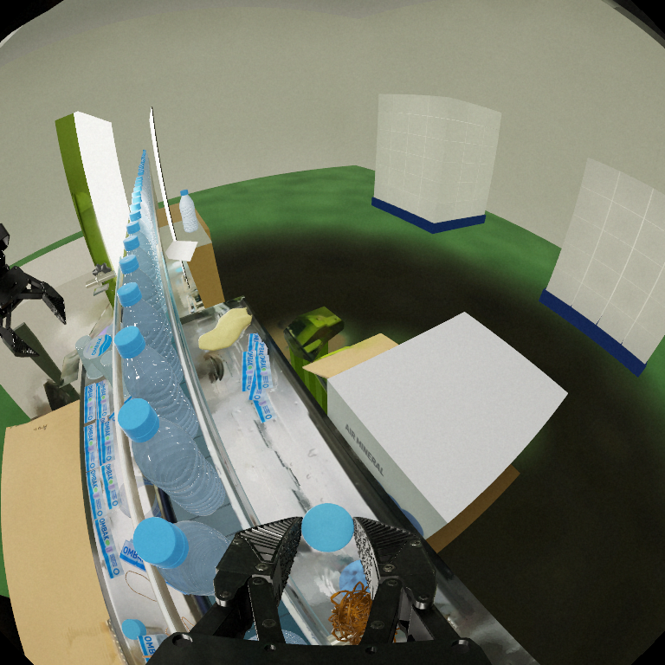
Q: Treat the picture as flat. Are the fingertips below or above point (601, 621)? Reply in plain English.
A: In the picture, the fingertips are above point (601, 621).
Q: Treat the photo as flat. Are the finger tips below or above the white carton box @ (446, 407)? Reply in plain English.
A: In the photo, the finger tips are below the white carton box @ (446, 407).
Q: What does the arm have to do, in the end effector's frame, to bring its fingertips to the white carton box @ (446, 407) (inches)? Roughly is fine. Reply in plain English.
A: Move the gripper 6 inches right, 2 inches up and 9 inches forward.
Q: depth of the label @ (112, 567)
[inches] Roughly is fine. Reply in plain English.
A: Its depth is about 11 inches.
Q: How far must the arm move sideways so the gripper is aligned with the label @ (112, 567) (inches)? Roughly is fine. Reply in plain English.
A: Close to 13 inches left.
